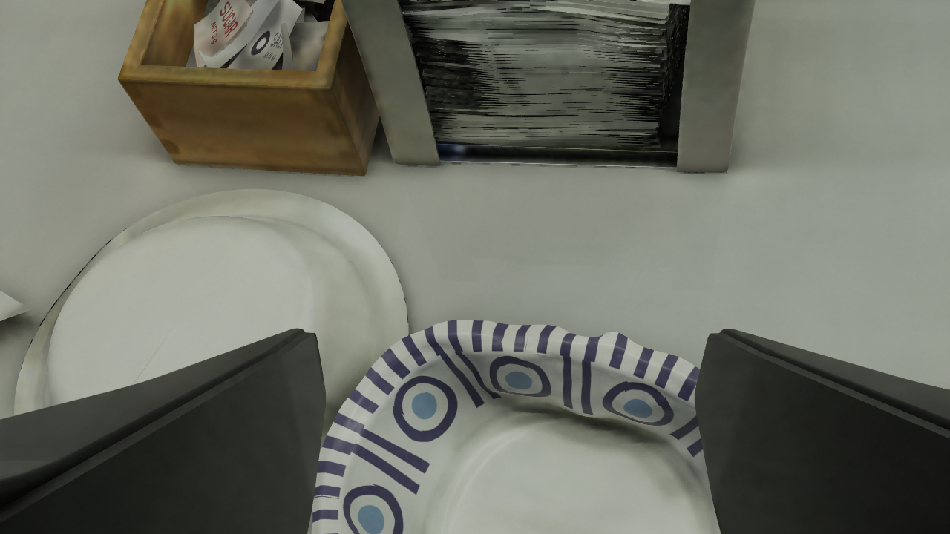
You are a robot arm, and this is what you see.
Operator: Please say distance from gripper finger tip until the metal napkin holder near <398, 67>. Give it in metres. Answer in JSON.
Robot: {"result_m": 0.284}
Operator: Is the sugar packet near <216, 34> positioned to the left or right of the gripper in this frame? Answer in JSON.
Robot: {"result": "left"}
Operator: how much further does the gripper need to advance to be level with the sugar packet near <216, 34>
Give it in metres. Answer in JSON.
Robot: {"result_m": 0.290}
